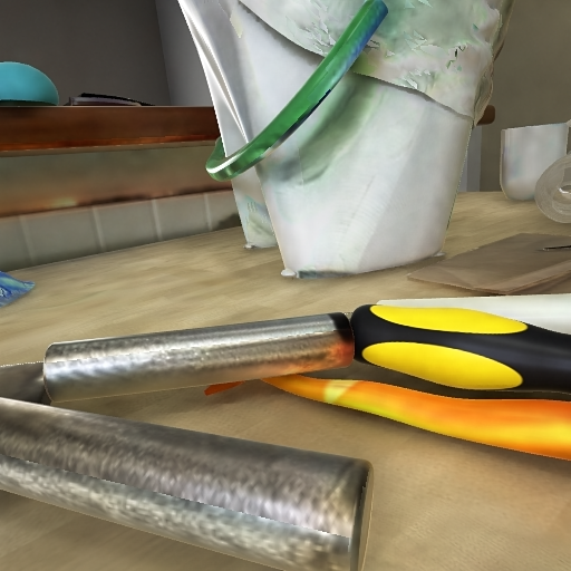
Q: Let me check the distance from the silver utensil seen at (121, 466) to pixel (373, 530).
(A) 32 mm
(B) 59 mm
A: B
Q: What distance is the silver utensil seen at (121, 466) from the camera at?
(A) 37 mm
(B) 305 mm
(C) 151 mm
(D) 75 mm
A: D
Q: Which one is closer up, the screwdriver seen at (417, 340) or pixel (50, 535)?
(A) the screwdriver seen at (417, 340)
(B) pixel (50, 535)
A: B
Q: Estimate the camera's range to pixel (163, 532).
(A) 114 mm
(B) 178 mm
(C) 277 mm
(D) 73 mm
A: D
Q: If I drew a straight line from pixel (369, 177) to the screwdriver seen at (417, 340), how long would it be?
(A) 237 mm
(B) 161 mm
A: B
Q: Which one is closer up, pixel (416, 278) or pixel (213, 485)?
(A) pixel (416, 278)
(B) pixel (213, 485)
A: B
Q: Report the depth value at pixel (373, 530).
(A) 278 mm
(B) 96 mm
(C) 163 mm
A: B
